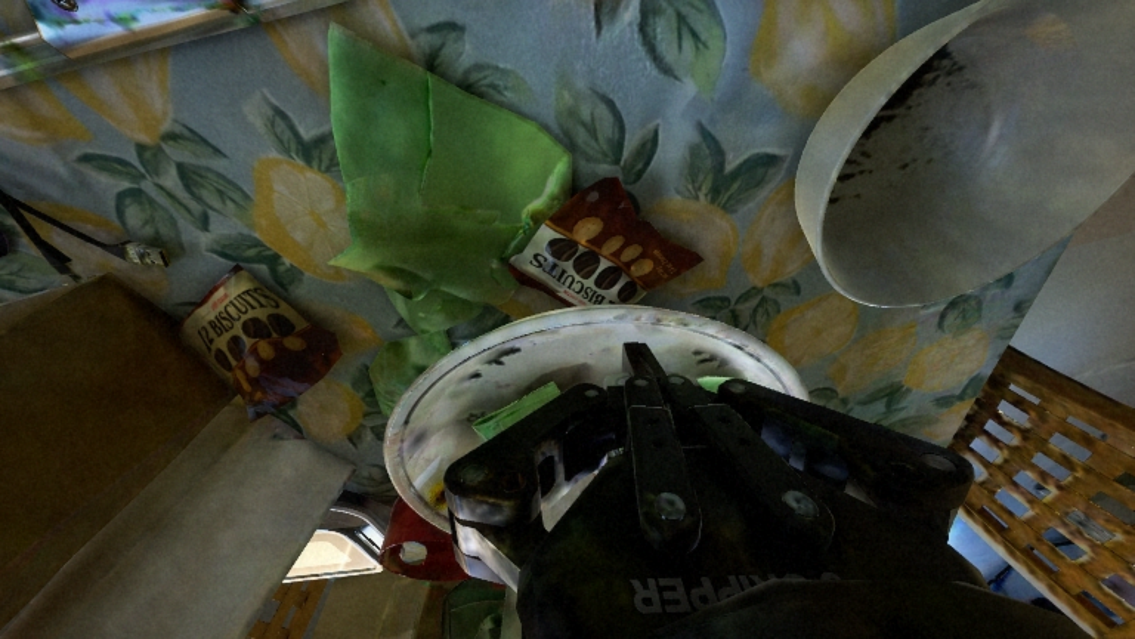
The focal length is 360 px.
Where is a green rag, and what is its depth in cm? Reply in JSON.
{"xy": [435, 225], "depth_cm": 20.4}
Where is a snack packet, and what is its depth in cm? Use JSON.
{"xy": [241, 308], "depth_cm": 24.4}
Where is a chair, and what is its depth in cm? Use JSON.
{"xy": [1075, 404], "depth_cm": 44.7}
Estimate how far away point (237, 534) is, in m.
0.260
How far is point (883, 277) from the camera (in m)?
0.218
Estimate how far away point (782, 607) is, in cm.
3.5
